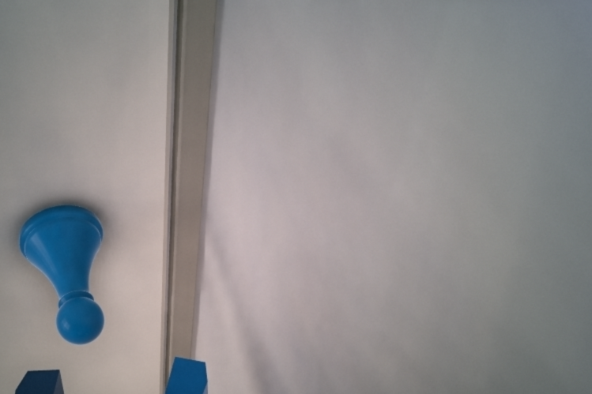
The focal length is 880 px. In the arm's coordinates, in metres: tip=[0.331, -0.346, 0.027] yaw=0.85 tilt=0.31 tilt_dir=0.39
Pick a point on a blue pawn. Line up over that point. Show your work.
Blue pawn: at (59, 244)
Going straight down, the gripper lands at: (112, 222)
Gap right in the picture: about -0.010 m
Gap up in the picture: about 0.006 m (as if seen from straight overhead; perspective puts the point's pixel below the landing spot)
Picture right, in the arm's axes = (cos(yaw), sin(yaw)) = (cos(0.85), sin(0.85)) = (0.660, 0.751)
Picture up, in the arm's axes = (-sin(yaw), cos(yaw)) = (-0.751, 0.660)
Move = gap right * picture right + gap up * picture up = -0.010 * (0.660, 0.751) + 0.006 * (-0.751, 0.660) = (-0.011, -0.004) m
Goal = tip + move = (0.331, -0.346) + (-0.011, -0.004) = (0.320, -0.350) m
Distance to move = sqrt((-0.011)^2 + (-0.004)^2) = 0.012 m
Lined up to begin with (within 0.02 m)? 0.012 < 0.02, so yes
